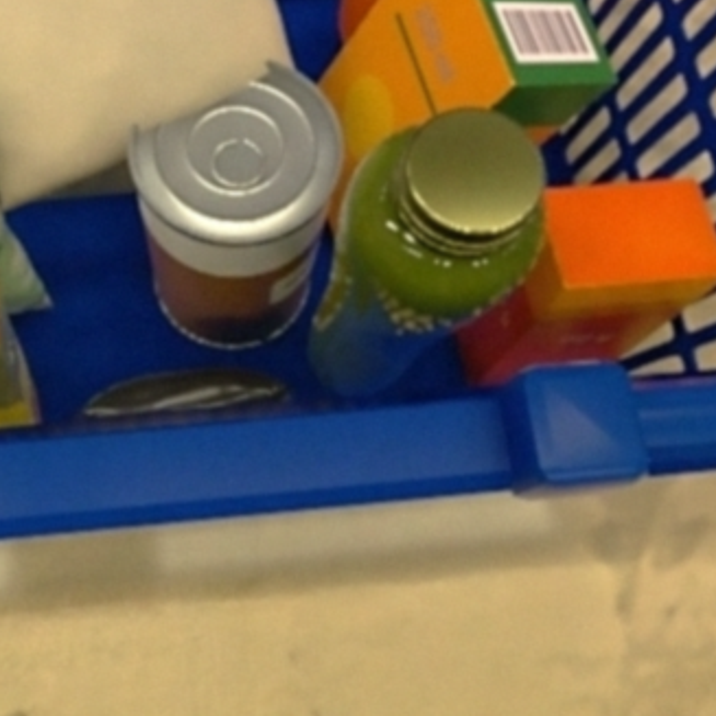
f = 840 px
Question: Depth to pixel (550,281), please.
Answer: 26.4 cm

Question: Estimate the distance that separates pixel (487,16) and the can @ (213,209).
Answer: 10.2 cm

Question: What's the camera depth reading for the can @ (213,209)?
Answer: 24.6 cm

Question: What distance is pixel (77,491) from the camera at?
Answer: 13.0 cm

